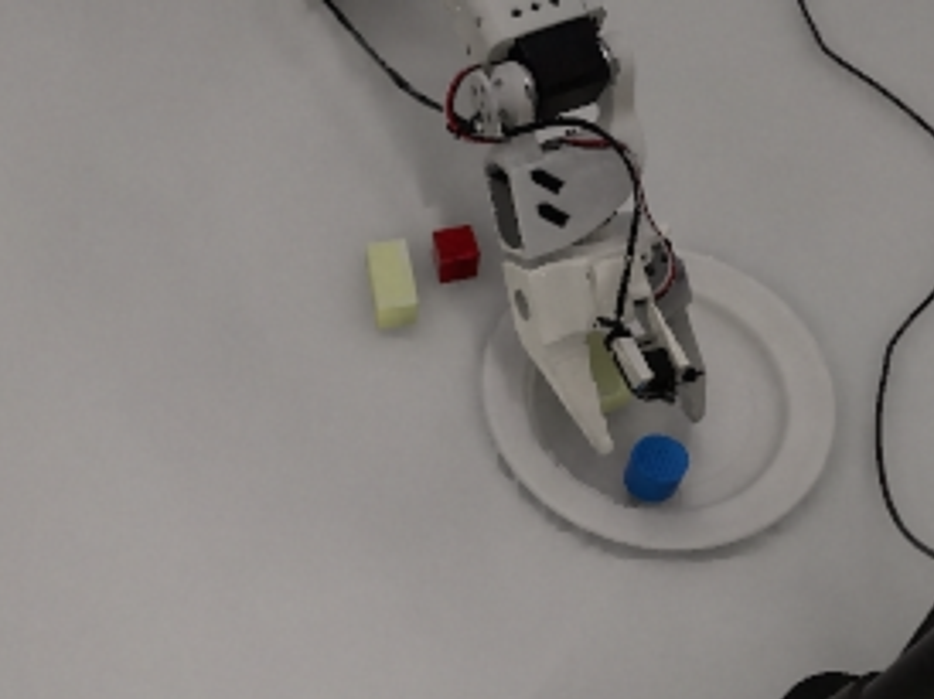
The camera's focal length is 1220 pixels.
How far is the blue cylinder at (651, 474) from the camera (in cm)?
55.6
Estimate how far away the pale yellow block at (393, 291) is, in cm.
63.8
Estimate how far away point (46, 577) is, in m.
0.56
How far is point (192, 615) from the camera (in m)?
0.55
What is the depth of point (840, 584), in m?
0.56
